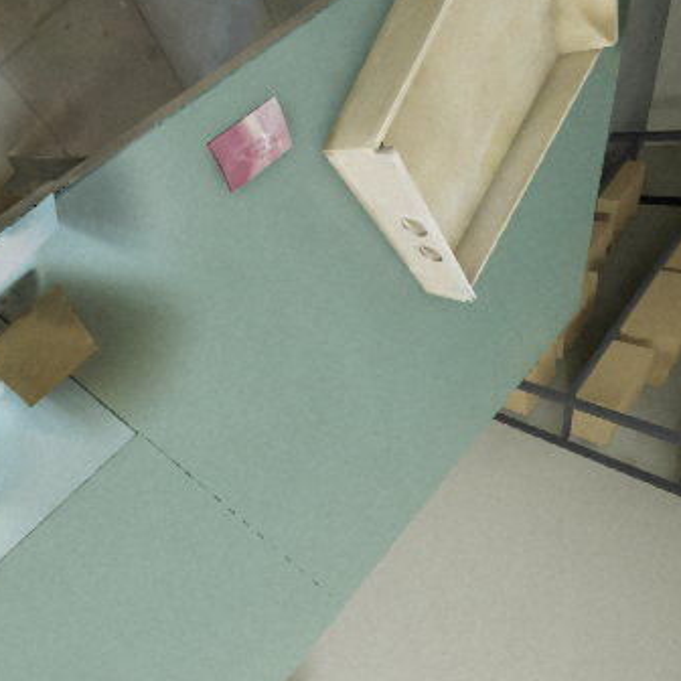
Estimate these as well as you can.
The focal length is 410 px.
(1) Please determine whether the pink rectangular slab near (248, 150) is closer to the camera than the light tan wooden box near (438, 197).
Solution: Yep
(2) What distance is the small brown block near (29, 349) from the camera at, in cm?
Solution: 25.8 cm
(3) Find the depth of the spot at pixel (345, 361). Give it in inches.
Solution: 18.8 in
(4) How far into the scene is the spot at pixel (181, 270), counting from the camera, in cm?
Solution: 32.1 cm
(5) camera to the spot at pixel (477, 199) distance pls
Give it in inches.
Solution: 22.0 in
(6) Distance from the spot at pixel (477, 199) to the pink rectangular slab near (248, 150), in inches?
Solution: 12.6 in
